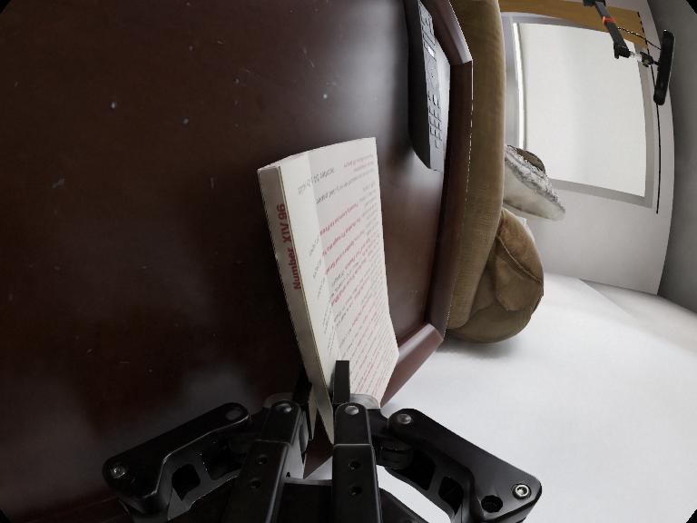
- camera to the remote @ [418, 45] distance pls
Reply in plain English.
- The remote @ [418, 45] sits 20.2 cm from the camera.
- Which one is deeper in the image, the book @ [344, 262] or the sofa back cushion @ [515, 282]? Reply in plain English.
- Of the two, the sofa back cushion @ [515, 282] and the book @ [344, 262], the farther is the sofa back cushion.
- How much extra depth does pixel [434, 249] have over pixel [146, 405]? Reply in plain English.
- Compared with pixel [146, 405], pixel [434, 249] is farther from the lens by 28.4 cm.
